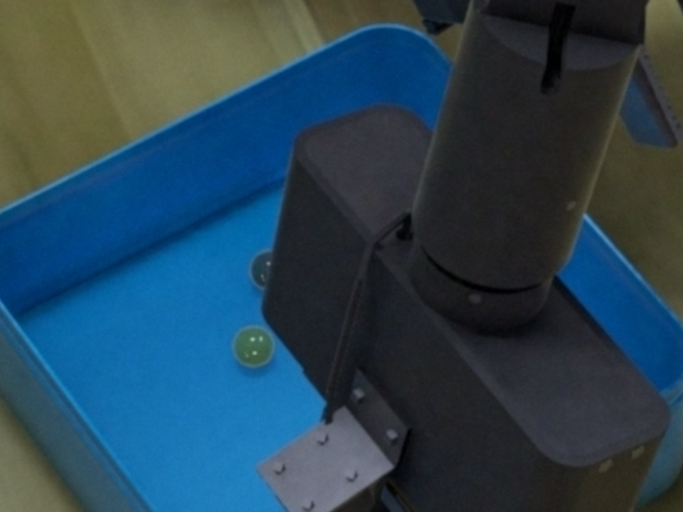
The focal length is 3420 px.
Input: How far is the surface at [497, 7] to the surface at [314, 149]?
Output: approximately 13 centimeters
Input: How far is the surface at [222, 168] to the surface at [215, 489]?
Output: approximately 13 centimeters
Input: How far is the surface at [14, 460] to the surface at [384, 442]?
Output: approximately 21 centimeters
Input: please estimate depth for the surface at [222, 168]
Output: approximately 124 centimeters
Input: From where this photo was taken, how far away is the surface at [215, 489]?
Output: approximately 118 centimeters
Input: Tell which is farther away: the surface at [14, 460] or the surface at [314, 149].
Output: the surface at [14, 460]
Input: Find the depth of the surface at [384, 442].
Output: approximately 103 centimeters
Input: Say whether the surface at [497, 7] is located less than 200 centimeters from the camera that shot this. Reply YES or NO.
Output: YES
